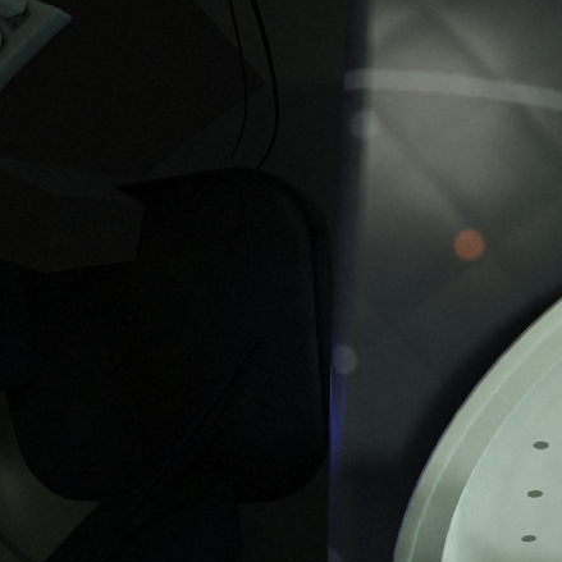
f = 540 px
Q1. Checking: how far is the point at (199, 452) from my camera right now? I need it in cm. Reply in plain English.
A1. 71.7 cm, roughly.

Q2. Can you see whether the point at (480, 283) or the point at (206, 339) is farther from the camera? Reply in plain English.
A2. The point at (206, 339) is the more distant one.

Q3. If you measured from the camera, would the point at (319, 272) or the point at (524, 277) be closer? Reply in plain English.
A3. The point at (524, 277) is closest.

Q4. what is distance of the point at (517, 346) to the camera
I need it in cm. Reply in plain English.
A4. The depth is 9.1 cm.

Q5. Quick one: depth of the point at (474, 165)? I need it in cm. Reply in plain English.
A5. Its depth is about 14.0 cm.

